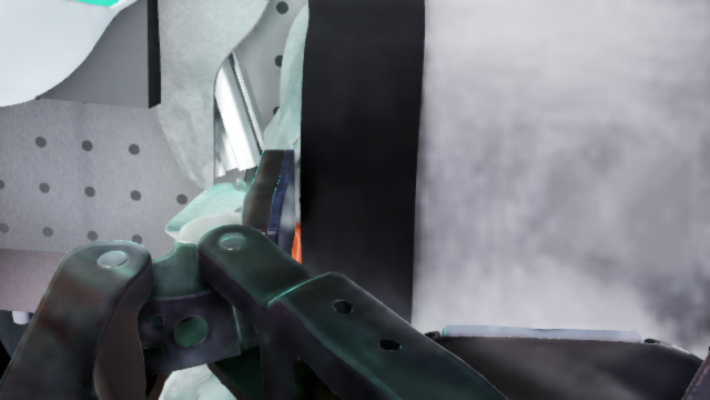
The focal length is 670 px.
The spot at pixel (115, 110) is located 235 millimetres from the end effector's fingertips.
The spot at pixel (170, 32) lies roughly 183 millimetres from the fingertips.
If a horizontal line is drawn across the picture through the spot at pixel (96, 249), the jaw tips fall above it.
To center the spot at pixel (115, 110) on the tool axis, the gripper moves 152 millimetres left and 50 millimetres down.
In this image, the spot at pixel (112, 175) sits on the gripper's left.
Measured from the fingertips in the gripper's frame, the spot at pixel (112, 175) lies 157 millimetres left, 84 millimetres down and 167 millimetres forward.
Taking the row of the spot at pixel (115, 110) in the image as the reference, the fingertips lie below it.
